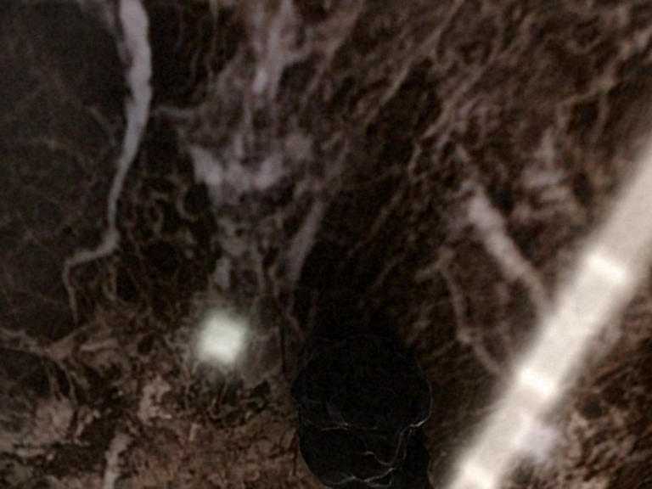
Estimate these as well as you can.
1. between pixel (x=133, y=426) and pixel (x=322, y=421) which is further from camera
pixel (x=133, y=426)
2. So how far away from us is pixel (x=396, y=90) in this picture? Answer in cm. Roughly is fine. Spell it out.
eleven centimetres
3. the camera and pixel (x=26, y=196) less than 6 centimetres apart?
no
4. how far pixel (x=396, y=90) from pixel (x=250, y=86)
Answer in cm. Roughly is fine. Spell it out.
three centimetres
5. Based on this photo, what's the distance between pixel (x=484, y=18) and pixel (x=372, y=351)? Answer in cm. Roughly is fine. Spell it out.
seven centimetres
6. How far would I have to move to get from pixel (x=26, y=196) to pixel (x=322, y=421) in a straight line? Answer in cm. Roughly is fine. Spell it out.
eight centimetres
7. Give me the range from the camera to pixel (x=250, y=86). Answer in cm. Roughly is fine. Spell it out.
eleven centimetres
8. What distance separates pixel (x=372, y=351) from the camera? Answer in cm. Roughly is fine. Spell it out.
twelve centimetres
